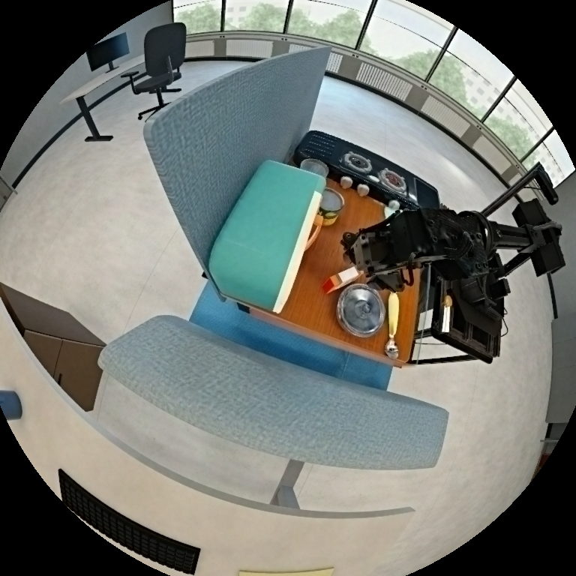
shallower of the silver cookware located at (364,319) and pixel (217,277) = pixel (217,277)
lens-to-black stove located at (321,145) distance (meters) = 0.495
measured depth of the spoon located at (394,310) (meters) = 0.394
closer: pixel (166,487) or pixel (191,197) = pixel (191,197)
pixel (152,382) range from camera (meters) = 0.211
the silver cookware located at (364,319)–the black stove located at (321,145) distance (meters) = 0.469
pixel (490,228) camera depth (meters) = 0.118
